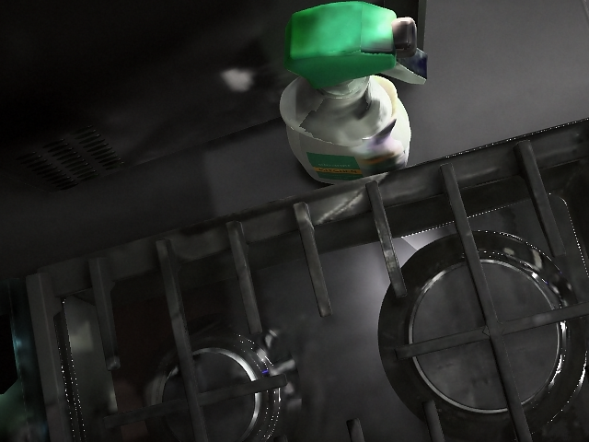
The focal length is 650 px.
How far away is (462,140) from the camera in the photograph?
1.939ft

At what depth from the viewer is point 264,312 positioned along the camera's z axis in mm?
566

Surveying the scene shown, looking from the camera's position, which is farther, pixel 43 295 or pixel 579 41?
pixel 579 41

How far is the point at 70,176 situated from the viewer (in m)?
0.592

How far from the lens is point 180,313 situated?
1.654ft

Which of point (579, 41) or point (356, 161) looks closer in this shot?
point (356, 161)

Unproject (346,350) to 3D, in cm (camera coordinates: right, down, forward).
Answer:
(4.4, 11.0, 54.9)

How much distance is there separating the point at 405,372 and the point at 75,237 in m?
0.344

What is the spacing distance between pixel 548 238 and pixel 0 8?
0.383 meters

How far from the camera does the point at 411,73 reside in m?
0.372

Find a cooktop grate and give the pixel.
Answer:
[433, 180]

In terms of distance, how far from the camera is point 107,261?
1.768 ft

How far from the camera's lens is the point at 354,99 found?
39.8 centimetres

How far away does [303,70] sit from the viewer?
1.184 ft

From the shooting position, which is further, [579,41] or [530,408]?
[579,41]

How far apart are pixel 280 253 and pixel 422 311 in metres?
0.131

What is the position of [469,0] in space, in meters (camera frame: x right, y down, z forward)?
(0.166, -0.209, 0.611)

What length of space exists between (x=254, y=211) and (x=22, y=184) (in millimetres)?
277
